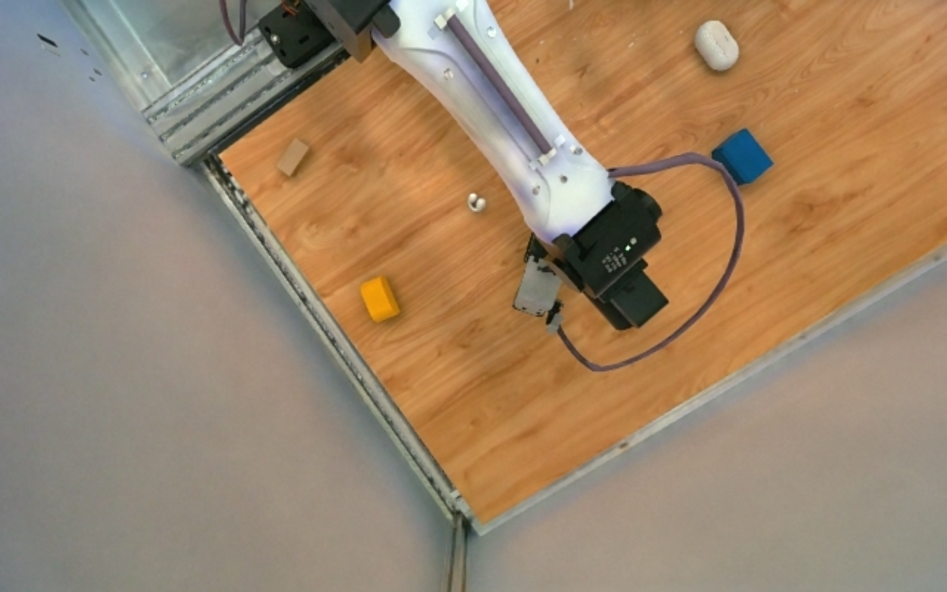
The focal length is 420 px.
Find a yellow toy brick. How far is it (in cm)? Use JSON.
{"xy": [376, 304], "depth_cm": 59.1}
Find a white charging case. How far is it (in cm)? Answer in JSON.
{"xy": [709, 39], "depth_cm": 56.1}
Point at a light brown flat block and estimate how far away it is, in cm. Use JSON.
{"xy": [295, 159], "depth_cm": 60.0}
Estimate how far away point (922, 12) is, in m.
0.575
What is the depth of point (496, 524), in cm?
68.6
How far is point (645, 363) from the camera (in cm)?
63.8
